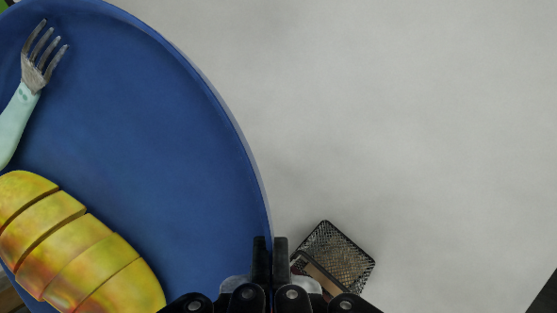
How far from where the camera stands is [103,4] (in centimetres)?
17.5

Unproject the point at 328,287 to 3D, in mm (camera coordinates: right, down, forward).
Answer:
(47, 123, 366)

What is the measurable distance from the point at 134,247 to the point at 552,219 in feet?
0.92

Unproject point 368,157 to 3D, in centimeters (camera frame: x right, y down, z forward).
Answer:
(7.3, 0.1, 31.6)

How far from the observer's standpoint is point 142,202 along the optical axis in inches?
8.72

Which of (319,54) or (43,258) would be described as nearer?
(43,258)

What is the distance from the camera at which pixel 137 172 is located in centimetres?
21.7

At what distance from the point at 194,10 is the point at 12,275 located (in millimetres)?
259

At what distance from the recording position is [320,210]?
351mm

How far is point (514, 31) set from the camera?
248mm

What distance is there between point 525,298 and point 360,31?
9.30 inches

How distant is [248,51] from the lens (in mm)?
335

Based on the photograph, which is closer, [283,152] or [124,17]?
[124,17]

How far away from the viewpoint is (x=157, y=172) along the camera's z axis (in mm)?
209

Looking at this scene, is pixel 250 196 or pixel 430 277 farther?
pixel 430 277

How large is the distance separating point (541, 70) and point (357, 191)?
15.5 centimetres

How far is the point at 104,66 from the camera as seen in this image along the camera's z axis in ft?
0.67

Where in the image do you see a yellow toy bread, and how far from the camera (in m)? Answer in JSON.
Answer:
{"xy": [73, 274], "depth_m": 0.219}
